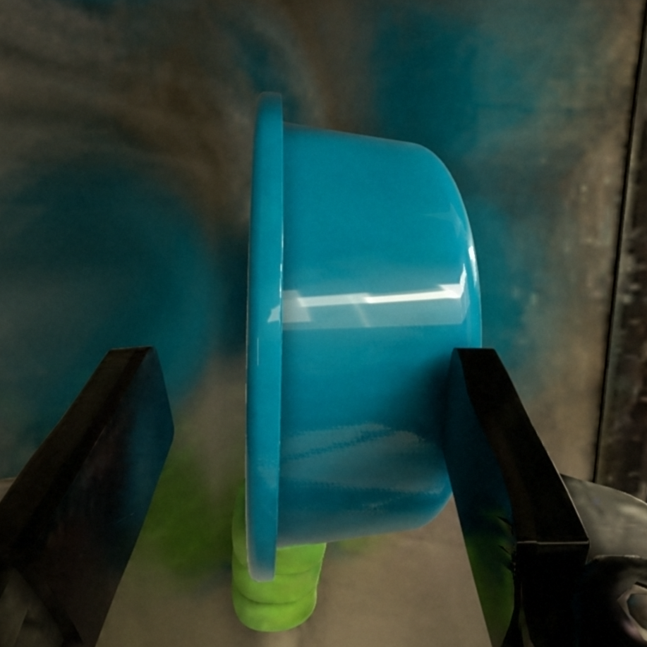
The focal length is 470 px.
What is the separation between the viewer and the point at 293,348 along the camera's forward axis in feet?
0.256

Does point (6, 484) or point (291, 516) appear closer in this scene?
point (6, 484)

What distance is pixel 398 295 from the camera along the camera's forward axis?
0.270 ft

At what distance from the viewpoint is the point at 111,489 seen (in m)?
0.062

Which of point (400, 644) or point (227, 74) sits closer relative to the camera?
point (227, 74)

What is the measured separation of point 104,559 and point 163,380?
0.030 metres

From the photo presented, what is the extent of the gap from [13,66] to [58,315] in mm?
60

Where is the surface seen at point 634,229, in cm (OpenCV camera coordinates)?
(8.7, -2.6, 13.1)

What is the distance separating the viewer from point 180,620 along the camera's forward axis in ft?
0.587

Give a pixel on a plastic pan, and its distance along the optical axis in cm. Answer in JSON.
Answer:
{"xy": [367, 363], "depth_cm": 8.1}

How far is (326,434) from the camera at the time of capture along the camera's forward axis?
0.082 m

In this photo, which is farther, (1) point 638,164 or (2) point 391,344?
(1) point 638,164

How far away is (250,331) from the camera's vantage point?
72 mm

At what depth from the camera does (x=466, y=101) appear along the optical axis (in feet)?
0.484

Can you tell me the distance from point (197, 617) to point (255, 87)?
200mm

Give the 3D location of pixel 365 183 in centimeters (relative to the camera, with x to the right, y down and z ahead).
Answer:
(0.8, -2.7, 9.0)

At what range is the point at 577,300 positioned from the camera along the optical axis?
0.146 m

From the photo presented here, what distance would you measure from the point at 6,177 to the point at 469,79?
0.130 metres
